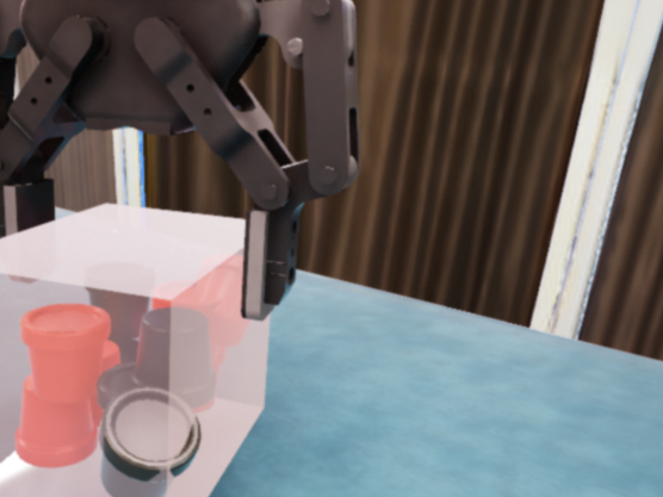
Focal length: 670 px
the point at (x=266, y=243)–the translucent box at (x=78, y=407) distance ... 7.7 centimeters
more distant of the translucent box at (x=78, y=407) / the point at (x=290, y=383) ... The point at (x=290, y=383)
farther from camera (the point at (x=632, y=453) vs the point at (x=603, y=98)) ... The point at (x=603, y=98)
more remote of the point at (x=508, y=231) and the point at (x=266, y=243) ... The point at (x=508, y=231)
